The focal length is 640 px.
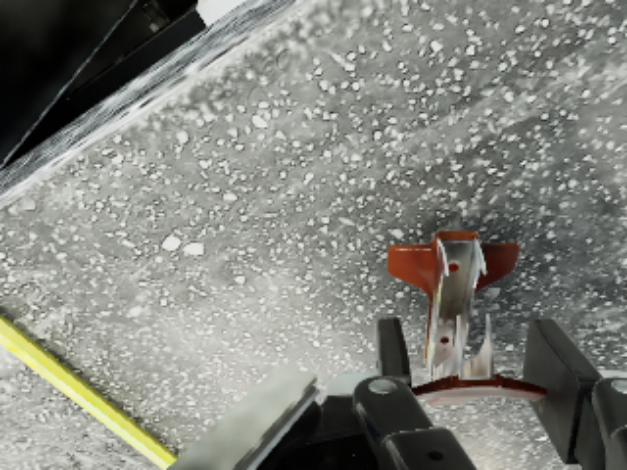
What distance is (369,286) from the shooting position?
21.2cm

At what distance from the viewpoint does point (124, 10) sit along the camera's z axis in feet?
2.561

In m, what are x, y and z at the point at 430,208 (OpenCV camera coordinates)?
(0.036, -0.007, 0.194)

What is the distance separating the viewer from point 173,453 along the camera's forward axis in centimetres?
26.7

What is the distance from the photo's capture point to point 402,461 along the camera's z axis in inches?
3.79

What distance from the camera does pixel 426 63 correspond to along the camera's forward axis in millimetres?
170

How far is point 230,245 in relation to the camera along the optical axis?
205 millimetres

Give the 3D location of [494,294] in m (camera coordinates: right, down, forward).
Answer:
(0.062, 0.021, 0.212)

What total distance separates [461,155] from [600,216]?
50 millimetres

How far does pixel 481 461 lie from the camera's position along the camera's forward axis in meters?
0.266

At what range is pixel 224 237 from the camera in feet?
0.667

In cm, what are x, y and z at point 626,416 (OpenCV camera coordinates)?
(5.9, 3.4, 11.3)

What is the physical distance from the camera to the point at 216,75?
174 mm
